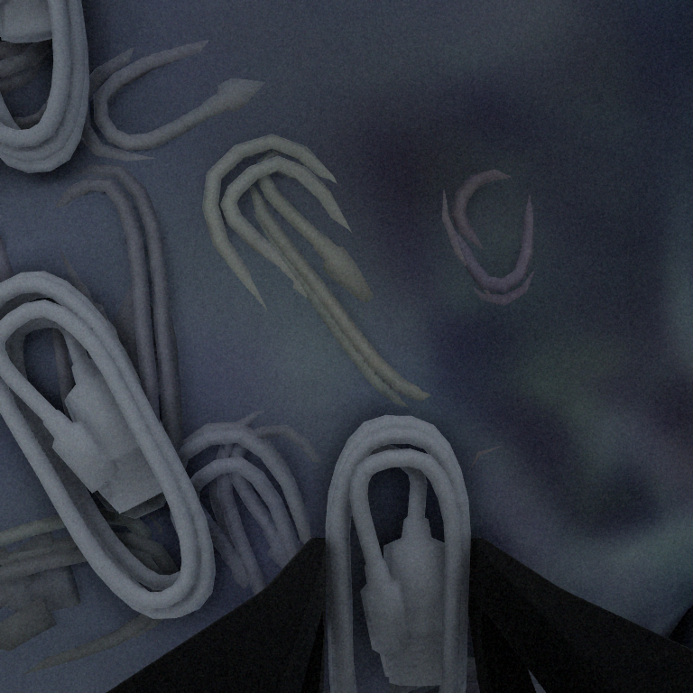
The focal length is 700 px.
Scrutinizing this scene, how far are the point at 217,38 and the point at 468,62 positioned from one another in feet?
0.176

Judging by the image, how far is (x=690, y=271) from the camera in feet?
0.502

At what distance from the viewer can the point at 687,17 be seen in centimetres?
15.4

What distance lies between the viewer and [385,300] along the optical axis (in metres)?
0.150

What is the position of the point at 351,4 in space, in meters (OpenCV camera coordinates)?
(0.001, -0.072, 0.147)

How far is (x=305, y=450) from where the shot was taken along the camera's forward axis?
0.151 metres

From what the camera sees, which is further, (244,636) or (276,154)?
(276,154)

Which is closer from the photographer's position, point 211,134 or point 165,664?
point 165,664

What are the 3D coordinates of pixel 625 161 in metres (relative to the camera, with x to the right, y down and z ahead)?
(0.060, -0.040, 0.150)

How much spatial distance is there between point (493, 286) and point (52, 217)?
9.2cm

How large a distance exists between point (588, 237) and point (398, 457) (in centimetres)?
6.4

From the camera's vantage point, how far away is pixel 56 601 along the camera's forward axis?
150mm

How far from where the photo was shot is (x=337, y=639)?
13.2 centimetres

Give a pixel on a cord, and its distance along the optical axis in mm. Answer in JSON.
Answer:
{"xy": [406, 596], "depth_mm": 133}

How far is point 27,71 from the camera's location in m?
0.146

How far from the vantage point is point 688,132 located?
0.153m

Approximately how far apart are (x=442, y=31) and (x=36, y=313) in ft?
0.332
